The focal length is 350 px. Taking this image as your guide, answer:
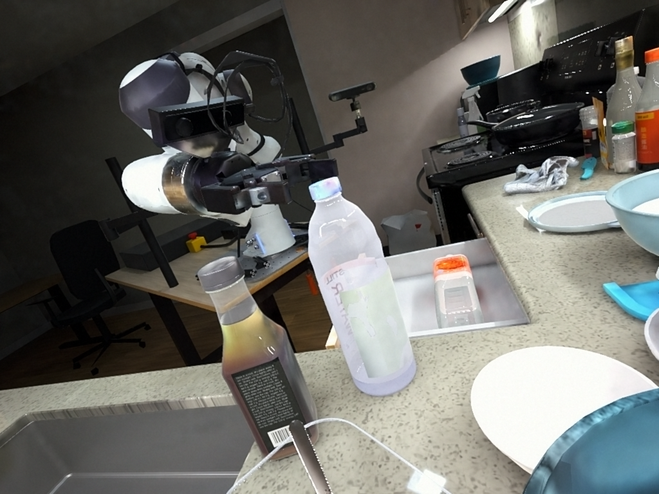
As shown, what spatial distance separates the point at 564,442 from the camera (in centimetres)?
18.6

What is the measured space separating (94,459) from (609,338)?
2.779 feet

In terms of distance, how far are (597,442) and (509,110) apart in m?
1.45

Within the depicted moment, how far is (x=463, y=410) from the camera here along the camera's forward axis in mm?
356

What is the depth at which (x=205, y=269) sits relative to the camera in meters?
0.33

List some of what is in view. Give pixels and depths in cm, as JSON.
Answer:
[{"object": "round lid", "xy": [557, 210], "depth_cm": 73.5}, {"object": "water bottle", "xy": [374, 339], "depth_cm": 37.9}, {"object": "brown tea bottle", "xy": [262, 381], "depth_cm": 33.7}, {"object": "metallic utensil", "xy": [320, 482], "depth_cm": 25.8}, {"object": "light blue bowl", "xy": [636, 190], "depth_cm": 52.4}]

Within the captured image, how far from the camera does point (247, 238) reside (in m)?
1.31

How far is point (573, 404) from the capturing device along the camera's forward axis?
0.30 m

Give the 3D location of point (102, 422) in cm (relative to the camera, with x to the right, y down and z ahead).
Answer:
(-39.2, 30.3, 60.2)

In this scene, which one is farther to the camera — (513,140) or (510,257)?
(513,140)

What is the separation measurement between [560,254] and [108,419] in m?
0.81

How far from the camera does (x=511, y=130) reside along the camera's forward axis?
114.7 centimetres

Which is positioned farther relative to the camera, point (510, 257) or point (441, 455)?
point (510, 257)

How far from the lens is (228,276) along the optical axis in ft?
1.05

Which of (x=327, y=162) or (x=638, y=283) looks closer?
(x=327, y=162)

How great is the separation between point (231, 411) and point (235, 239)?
3.318 ft

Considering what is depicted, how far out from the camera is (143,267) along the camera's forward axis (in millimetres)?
1666

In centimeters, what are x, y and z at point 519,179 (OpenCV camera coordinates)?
(53.5, -18.9, 98.4)
